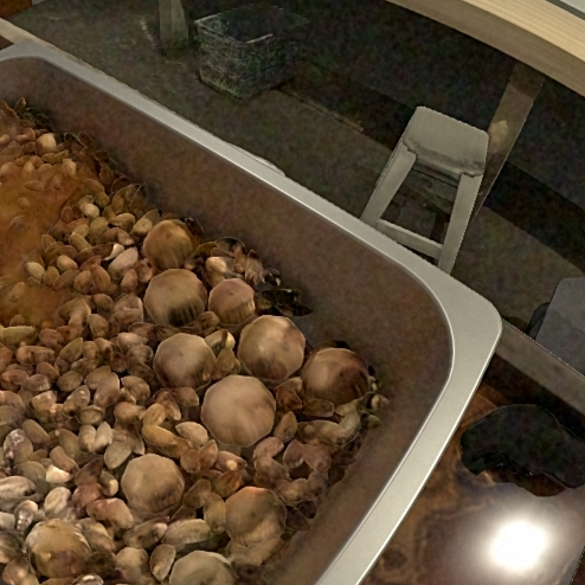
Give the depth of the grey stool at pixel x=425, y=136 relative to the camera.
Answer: roughly 127.0cm
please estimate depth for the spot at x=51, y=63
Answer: roughly 36.2cm
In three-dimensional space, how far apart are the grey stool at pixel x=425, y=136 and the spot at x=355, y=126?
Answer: roughly 79.5cm
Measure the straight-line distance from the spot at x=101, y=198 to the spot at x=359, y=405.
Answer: roughly 27.4cm
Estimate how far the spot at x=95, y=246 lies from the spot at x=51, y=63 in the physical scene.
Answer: roughly 19.6cm
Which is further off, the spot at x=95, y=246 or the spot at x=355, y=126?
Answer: the spot at x=355, y=126
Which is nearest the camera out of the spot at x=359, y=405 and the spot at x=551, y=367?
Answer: the spot at x=359, y=405
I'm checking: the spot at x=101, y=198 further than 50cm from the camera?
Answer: no
